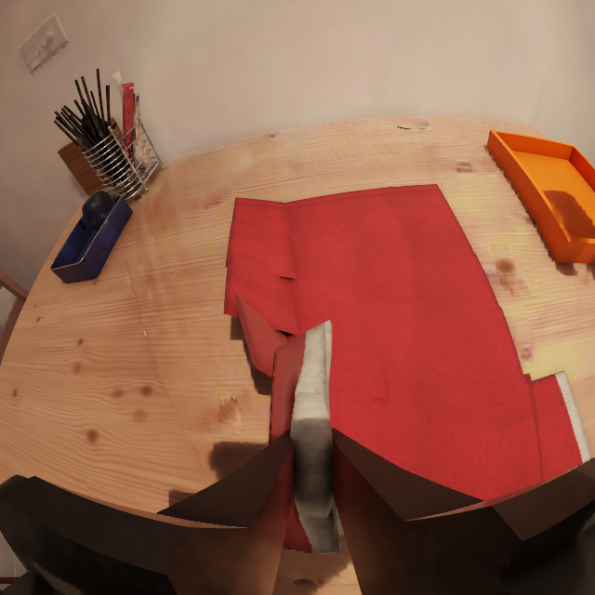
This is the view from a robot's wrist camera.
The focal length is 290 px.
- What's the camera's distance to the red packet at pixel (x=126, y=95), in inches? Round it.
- 15 inches
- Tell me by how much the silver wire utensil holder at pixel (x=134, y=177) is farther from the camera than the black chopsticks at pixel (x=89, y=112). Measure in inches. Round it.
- 6 inches
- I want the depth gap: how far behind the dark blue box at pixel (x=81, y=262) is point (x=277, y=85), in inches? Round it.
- 5 inches
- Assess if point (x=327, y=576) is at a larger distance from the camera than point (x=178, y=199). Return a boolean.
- False
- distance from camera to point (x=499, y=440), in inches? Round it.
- 7 inches
